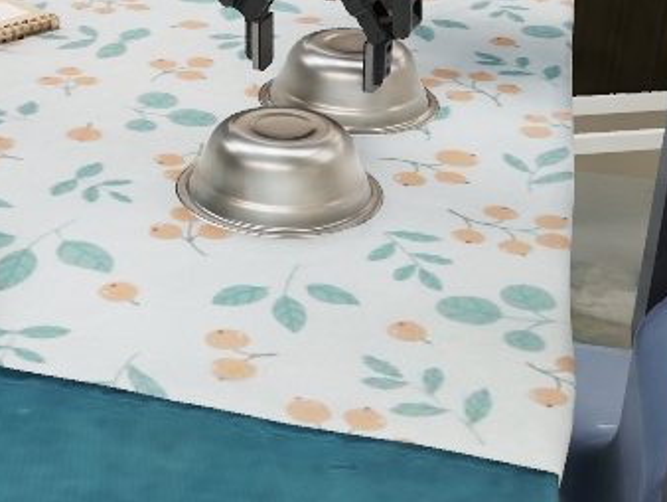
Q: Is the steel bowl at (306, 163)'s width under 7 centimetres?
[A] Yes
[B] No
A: B
